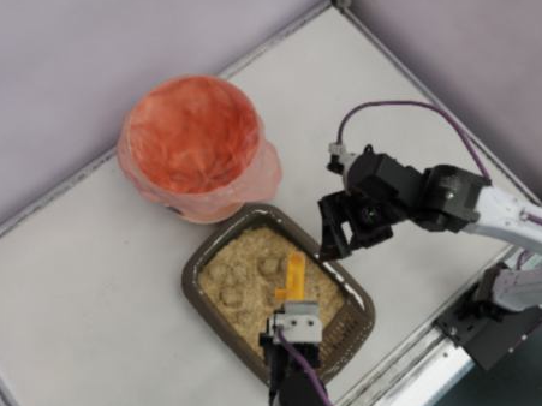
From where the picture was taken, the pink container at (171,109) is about 97 cm away.
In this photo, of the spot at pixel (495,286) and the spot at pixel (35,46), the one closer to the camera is the spot at pixel (35,46).
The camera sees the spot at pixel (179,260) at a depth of 107 cm.
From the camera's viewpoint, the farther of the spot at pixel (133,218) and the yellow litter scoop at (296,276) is the spot at pixel (133,218).
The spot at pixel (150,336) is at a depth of 102 cm.
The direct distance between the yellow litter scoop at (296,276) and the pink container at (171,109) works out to 40 cm.
